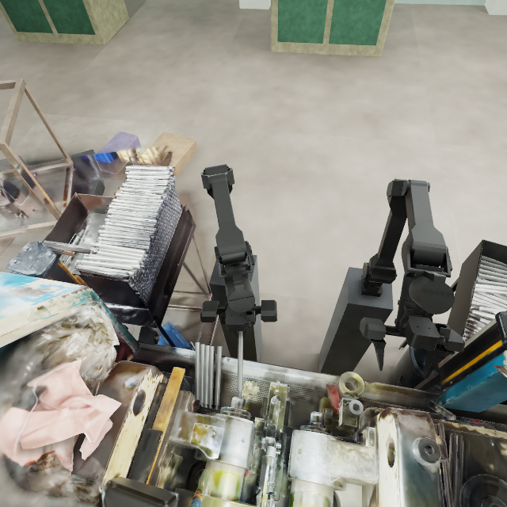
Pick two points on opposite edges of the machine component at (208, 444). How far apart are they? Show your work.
Actual span ≈ 17.2 cm
Edge pixels: (164, 437), (251, 451)
Apparent span = √((251 - 164)² + (451 - 437)²) = 88 px
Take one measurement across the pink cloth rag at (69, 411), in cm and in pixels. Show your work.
Actual span ≈ 12.5 cm
Edge pixels: (36, 397), (110, 429)
Apparent span = √((110 - 36)² + (429 - 397)²) = 81 px
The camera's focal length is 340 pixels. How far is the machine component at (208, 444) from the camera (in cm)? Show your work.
Distance = focal length × actual span / apparent span = 340 × 17.2 / 88 = 66.5 cm
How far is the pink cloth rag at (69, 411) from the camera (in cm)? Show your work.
Distance = focal length × actual span / apparent span = 340 × 12.5 / 81 = 52.5 cm
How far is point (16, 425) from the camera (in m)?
0.496
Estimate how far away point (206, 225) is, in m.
2.421
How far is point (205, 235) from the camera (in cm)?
236.8
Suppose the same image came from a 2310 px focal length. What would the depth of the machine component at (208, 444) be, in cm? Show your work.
Distance = focal length × actual span / apparent span = 2310 × 17.2 / 88 = 451.5 cm
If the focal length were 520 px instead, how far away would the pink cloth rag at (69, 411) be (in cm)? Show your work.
Distance = focal length × actual span / apparent span = 520 × 12.5 / 81 = 80.2 cm
